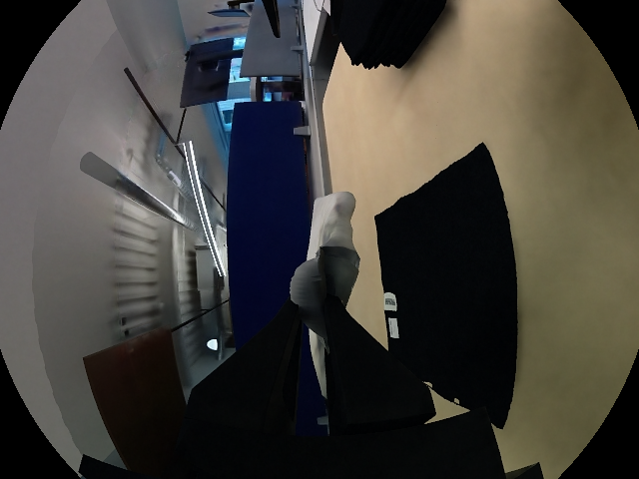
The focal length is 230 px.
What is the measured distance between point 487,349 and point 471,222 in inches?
5.62

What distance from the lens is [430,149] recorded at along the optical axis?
0.914 feet

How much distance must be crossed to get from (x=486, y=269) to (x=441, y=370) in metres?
0.168

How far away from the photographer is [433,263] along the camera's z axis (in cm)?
29.3

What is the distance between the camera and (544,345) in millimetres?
118

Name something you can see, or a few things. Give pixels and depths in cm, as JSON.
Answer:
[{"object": "folded white towel", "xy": [338, 248], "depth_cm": 8.8}, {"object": "folded black towel", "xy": [385, 27], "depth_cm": 20.9}]

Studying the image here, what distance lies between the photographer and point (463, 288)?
233 millimetres

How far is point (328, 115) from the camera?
0.813 meters

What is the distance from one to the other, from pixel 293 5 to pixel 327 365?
2.009m

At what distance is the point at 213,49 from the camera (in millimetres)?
1198

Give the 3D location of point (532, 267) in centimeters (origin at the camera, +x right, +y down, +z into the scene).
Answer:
(18.6, 2.5, 14.2)

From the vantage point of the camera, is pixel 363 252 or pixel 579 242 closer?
pixel 579 242

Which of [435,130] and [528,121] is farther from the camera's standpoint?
[435,130]

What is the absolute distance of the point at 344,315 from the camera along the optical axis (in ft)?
0.245

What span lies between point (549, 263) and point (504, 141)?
119 mm

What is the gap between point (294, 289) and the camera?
0.293 ft

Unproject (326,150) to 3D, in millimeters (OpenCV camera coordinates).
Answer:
(30, -358, 887)

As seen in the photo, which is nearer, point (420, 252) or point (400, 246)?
point (420, 252)
